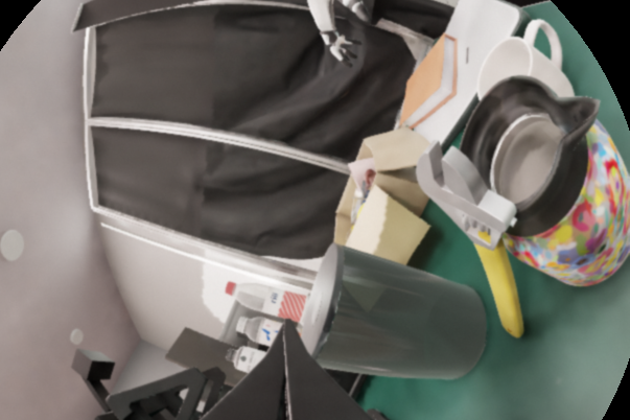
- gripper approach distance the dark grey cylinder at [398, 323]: 6 cm.
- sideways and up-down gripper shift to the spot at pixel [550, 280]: Right: 23 cm and up: 0 cm.
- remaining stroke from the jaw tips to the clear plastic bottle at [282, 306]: 32 cm.
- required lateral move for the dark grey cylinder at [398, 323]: Right.
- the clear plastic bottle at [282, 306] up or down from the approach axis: Down.
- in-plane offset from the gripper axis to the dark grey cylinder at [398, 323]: Right: 9 cm and down: 5 cm.
